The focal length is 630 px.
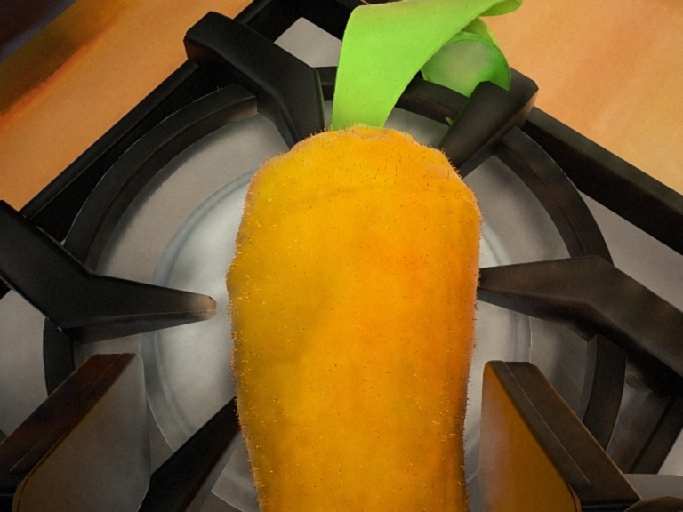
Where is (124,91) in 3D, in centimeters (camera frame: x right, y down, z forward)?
(-6.2, -4.7, 18.0)

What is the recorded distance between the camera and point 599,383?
118 millimetres

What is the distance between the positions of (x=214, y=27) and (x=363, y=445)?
0.10m

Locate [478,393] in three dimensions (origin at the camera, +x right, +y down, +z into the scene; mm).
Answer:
(28, 28, 127)

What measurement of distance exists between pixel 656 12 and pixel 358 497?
0.582 ft

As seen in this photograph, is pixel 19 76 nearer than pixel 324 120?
No

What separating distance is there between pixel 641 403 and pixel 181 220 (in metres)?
0.11

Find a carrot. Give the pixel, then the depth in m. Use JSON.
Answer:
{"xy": [330, 424], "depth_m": 0.082}

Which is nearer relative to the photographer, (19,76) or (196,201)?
(196,201)

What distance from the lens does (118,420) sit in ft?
0.27

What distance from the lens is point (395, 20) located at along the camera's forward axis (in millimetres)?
120

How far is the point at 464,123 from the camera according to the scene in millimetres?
134

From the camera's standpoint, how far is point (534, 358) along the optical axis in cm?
13.7

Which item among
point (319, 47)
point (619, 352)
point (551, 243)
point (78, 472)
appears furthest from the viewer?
point (319, 47)

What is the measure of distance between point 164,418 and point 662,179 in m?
0.14

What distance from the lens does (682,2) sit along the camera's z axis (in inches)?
7.54

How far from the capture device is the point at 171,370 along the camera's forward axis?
0.13 m

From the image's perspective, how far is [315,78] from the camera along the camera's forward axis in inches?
5.47
